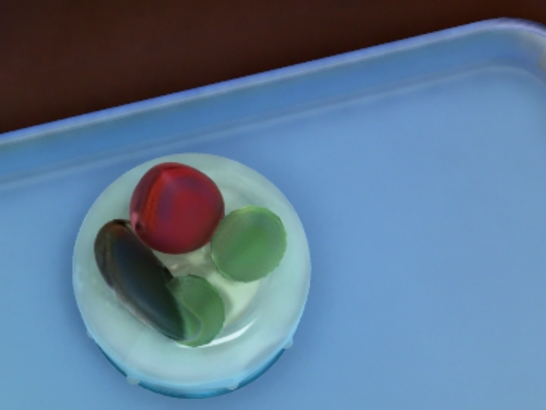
does the camera sit more than 0.3 m from the point at (x=467, y=148) Answer: yes
In this picture, how far from the camera is the point at (x=41, y=342)? Answer: approx. 0.400 m
From the camera, how far is the blue cupcake located at (x=209, y=234)? Answer: approx. 0.359 m
What's the range from the camera to the point at (x=400, y=127)? Answer: approx. 0.426 m
Could you estimate how far the point at (x=228, y=114) is from the camera? Answer: approx. 0.420 m
